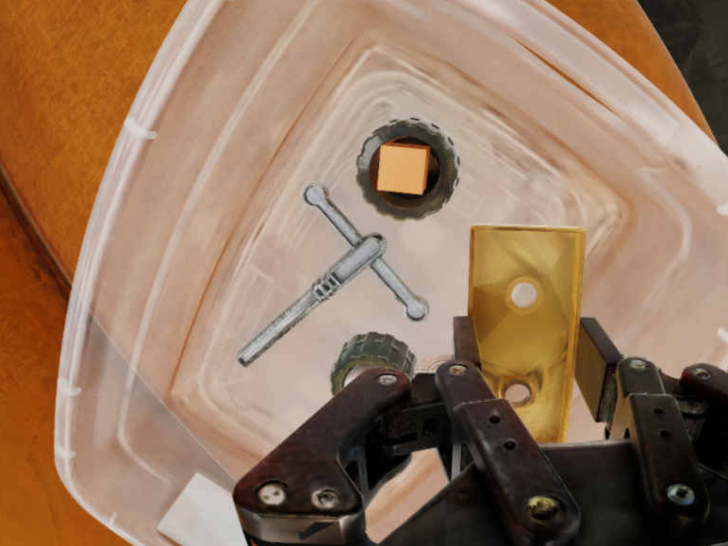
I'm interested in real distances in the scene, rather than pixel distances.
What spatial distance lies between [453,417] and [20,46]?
1.545 ft

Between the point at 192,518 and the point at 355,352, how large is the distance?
7.29 inches

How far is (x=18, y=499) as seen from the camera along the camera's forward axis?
28.3cm

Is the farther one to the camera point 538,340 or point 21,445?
point 21,445

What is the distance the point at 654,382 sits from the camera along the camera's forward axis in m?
0.105

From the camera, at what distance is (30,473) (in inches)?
11.72

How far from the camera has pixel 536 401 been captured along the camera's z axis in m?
0.169

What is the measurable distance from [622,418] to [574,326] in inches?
2.30

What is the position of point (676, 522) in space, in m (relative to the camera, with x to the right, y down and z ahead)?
(0.049, 0.042, 0.059)

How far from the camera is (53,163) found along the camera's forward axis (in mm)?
358

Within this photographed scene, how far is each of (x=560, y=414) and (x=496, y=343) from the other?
0.040 m

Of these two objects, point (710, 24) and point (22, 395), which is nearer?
point (22, 395)

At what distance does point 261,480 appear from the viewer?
83 mm

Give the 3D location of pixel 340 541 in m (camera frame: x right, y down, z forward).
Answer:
(-0.006, 0.047, 0.076)

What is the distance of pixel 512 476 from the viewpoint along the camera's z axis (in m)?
0.076

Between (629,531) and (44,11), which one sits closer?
(629,531)

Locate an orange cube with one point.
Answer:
(400, 167)

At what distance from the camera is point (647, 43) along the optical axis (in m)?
0.278
